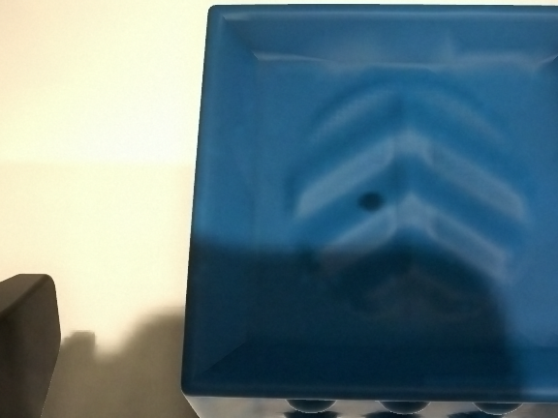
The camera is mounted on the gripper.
Operator: How far into the scene is the surface at [38, 400], counting from the camera?
Robot: 10 cm.
Operator: How far does the camera sit from the surface at [15, 417]?
Robot: 10 cm.
Operator: quick q: the surface at [170, 317] under 7.2 cm from the cam? Reply YES or NO.
Robot: NO.
Operator: How far does the surface at [289, 291] lie from the point of view of this shot?
Robot: 11 cm.
